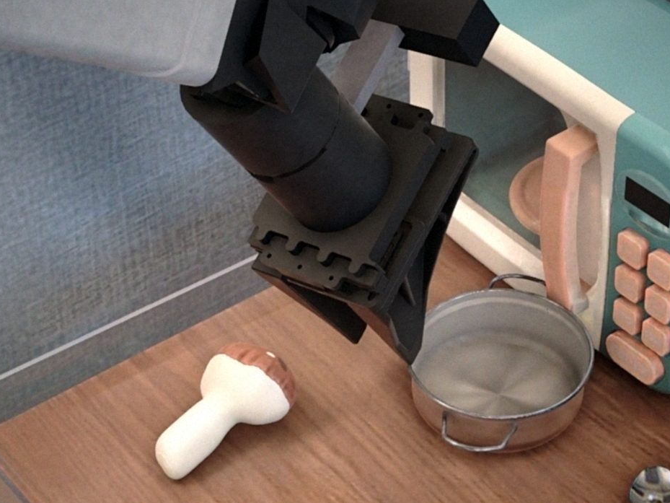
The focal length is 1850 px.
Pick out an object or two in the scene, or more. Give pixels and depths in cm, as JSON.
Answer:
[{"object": "spoon", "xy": [655, 483], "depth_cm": 91.8}, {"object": "silver metal pot", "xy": [500, 390], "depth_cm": 98.2}]

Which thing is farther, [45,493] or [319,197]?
[45,493]

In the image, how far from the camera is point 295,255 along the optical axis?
2.944 feet

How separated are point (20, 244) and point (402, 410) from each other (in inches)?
9.33

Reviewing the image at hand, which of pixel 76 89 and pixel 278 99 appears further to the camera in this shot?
pixel 76 89

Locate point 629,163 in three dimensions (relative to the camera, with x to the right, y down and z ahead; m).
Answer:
(0.144, -0.043, 0.908)

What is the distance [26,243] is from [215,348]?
124mm

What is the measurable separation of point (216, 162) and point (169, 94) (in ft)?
0.18

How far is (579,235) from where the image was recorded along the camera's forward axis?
98.6 cm

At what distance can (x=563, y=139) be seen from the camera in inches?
36.83

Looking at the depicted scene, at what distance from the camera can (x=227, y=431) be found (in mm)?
954

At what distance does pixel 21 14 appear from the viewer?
62.1 cm

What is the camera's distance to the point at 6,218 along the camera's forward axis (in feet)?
3.37

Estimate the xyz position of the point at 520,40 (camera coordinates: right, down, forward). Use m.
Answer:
(0.095, -0.108, 0.955)

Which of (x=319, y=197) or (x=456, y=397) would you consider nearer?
(x=319, y=197)

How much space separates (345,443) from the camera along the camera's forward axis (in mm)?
960

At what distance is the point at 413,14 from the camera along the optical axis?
34.76 inches

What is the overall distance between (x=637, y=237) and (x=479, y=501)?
0.15 m
